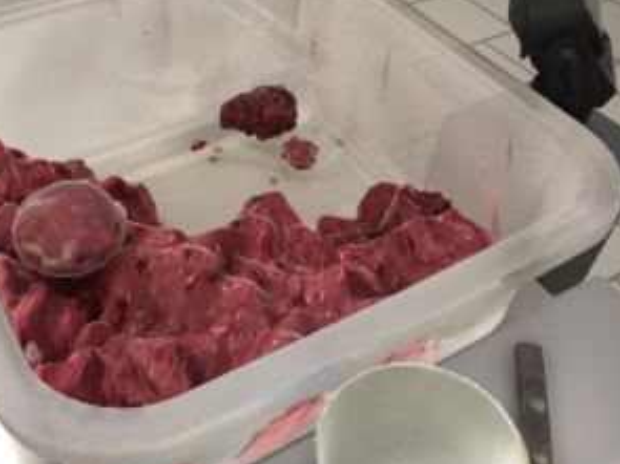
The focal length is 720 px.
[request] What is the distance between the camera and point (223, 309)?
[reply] About 43.1 cm.
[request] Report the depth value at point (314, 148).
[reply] About 63.7 cm.
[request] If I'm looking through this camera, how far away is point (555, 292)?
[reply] About 81.4 cm.
